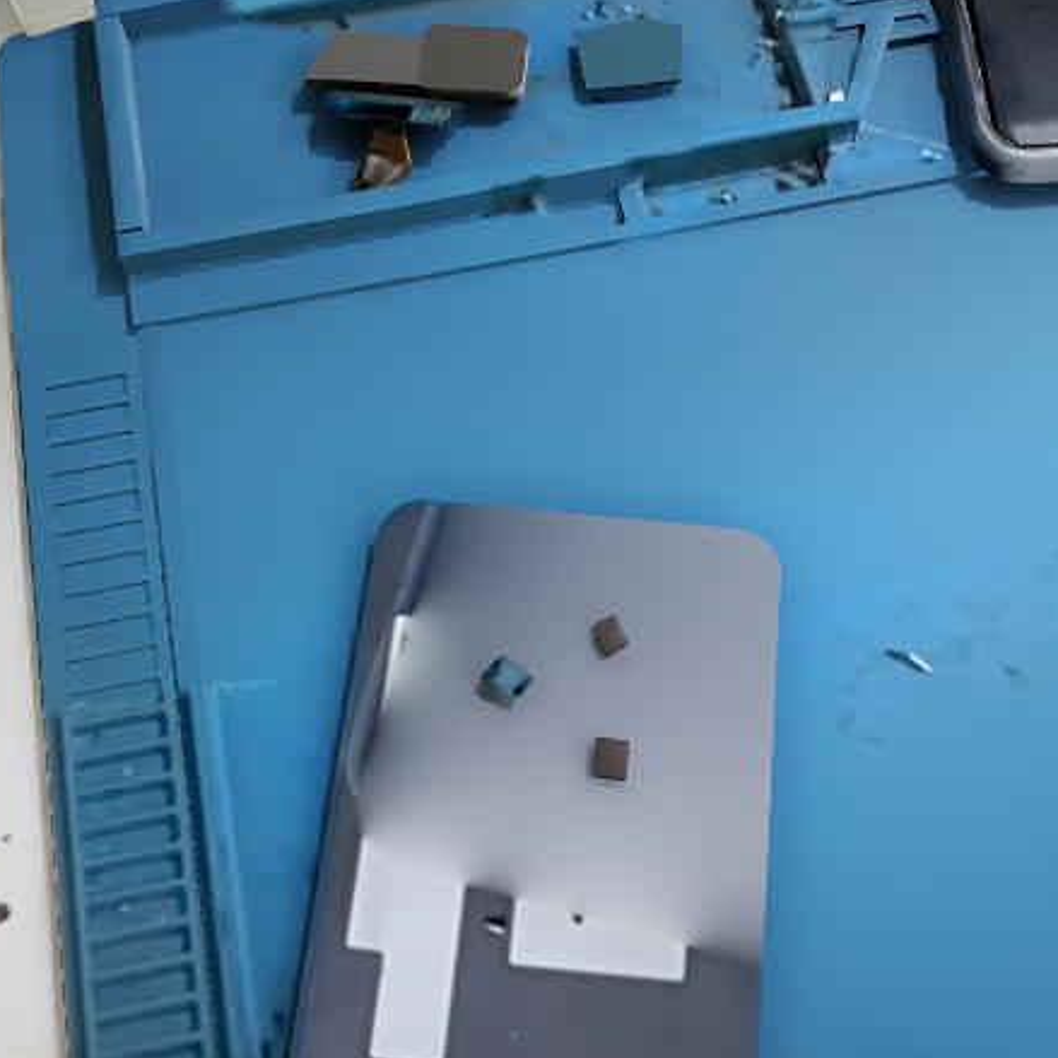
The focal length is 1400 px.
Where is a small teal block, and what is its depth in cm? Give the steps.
Pixel: (639, 66)
Opposite edges: (578, 60), (681, 49)
Size in pixels = sqrt((681 - 578)**2 + (60 - 49)**2) = 104 px
Real size ~ 2.2 cm
Depth = focal length * real size / size in pixels = 1400 * 2.2 / 104 = 29.6 cm
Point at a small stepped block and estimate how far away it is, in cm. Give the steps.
Pixel: (403, 61)
Opposite edges: (318, 55), (527, 68)
Size in pixels = sqrt((527 - 318)**2 + (68 - 55)**2) = 209 px
Real size ~ 4.3 cm
Depth = focal length * real size / size in pixels = 1400 * 4.3 / 209 = 28.8 cm
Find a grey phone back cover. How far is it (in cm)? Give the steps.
Pixel: (574, 970)
Opposite edges: (316, 896), (763, 915)
Size in pixels = sqrt((763 - 316)**2 + (915 - 896)**2) = 447 px
Real size ~ 7.2 cm
Depth = focal length * real size / size in pixels = 1400 * 7.2 / 447 = 22.6 cm
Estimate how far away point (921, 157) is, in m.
0.284
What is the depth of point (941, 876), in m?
0.231
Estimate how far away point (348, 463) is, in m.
0.262
